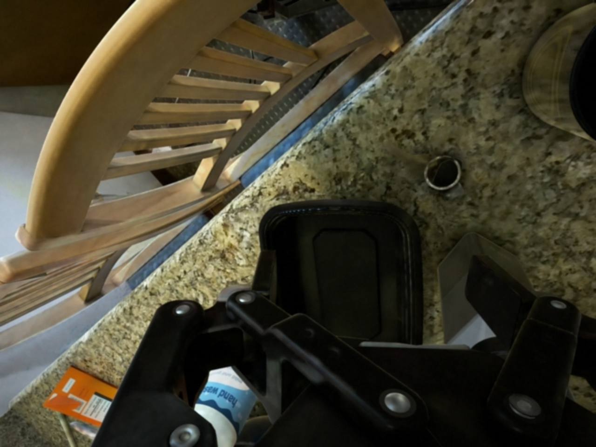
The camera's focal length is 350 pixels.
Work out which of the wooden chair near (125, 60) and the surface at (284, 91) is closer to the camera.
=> the wooden chair near (125, 60)
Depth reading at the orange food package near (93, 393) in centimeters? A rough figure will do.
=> 59cm
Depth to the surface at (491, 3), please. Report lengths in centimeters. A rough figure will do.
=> 26cm
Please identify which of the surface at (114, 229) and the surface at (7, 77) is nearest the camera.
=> the surface at (114, 229)
